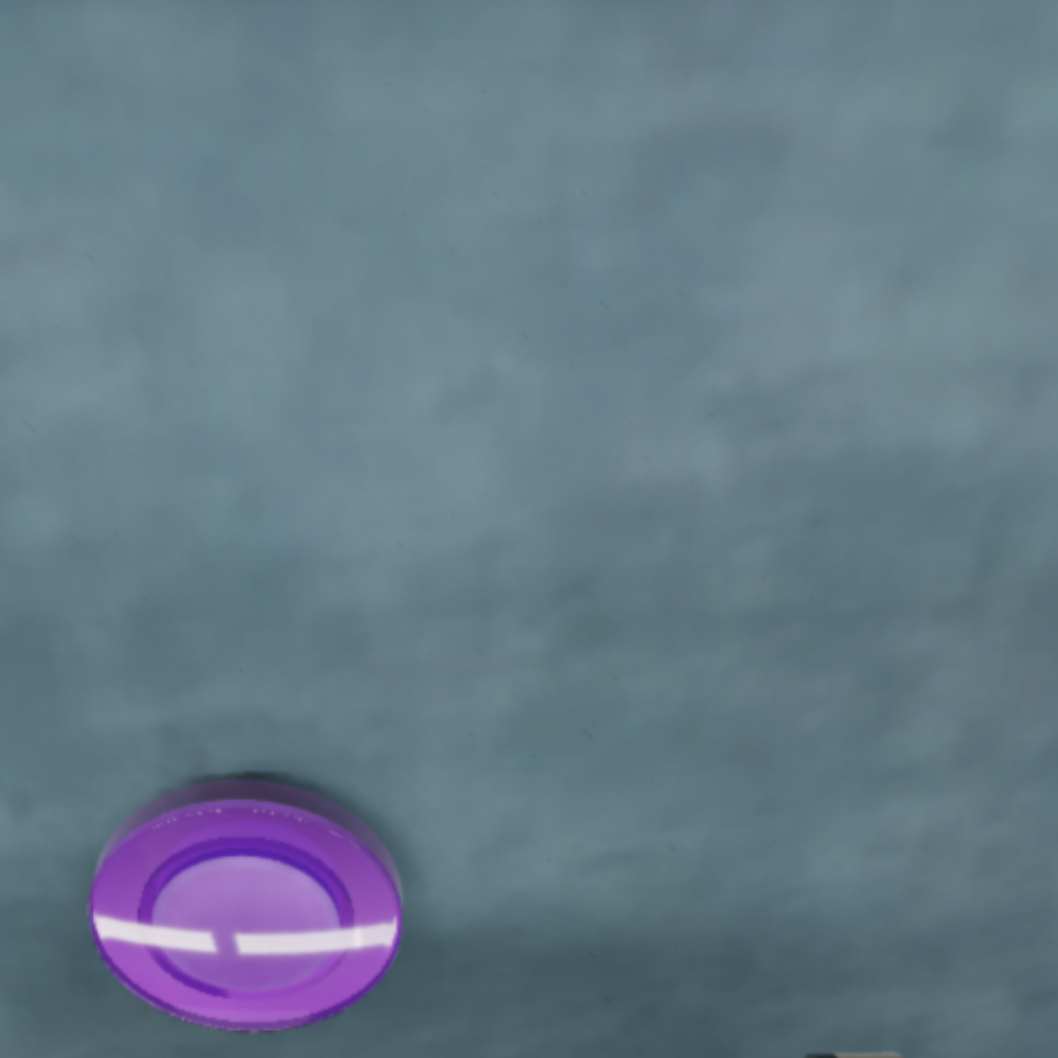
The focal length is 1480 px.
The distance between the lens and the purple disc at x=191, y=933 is 5.6 in.
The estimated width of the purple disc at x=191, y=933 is 1.2 in.
